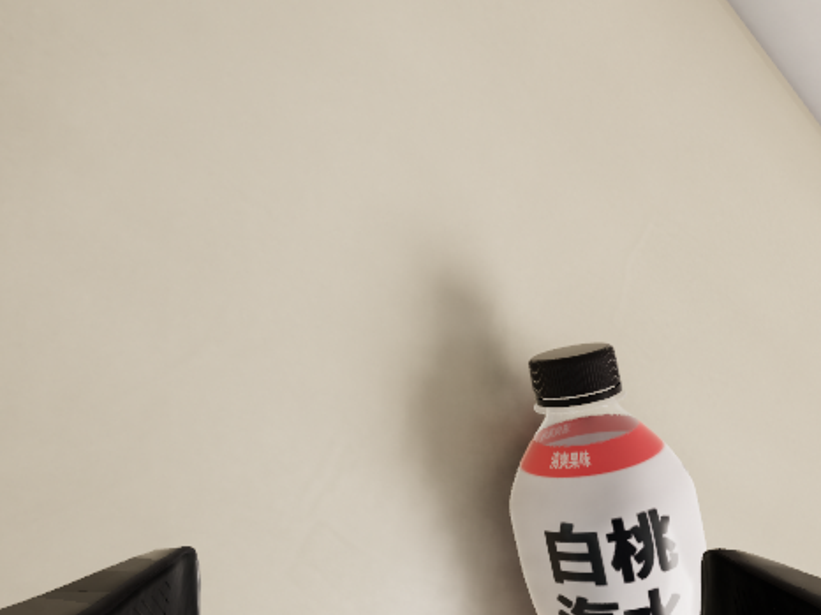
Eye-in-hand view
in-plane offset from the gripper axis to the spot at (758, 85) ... right: 7.1 inches, then up: 6.3 inches
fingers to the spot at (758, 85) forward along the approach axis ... 10.8 inches
